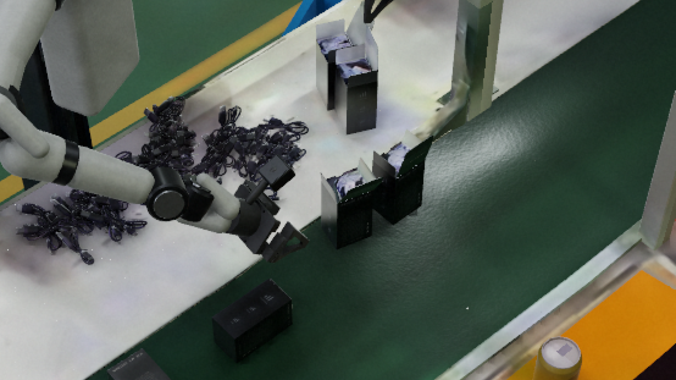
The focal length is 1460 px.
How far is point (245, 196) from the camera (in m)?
2.247
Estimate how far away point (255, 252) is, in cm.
222.0
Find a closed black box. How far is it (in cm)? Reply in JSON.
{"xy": [143, 374], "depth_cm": 221.7}
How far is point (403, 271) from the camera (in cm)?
240.6
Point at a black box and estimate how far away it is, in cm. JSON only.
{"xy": [339, 224], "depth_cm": 238.5}
